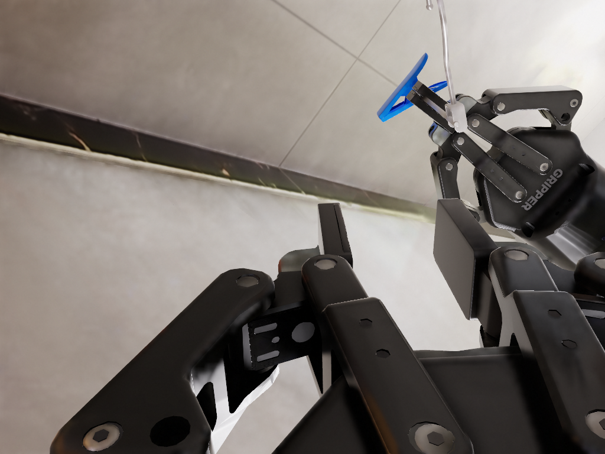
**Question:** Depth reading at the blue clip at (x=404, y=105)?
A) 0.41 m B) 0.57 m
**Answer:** A

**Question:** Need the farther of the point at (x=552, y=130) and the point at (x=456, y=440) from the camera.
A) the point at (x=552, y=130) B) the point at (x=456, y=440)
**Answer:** A

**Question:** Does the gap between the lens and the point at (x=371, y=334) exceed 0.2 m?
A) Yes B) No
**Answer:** B

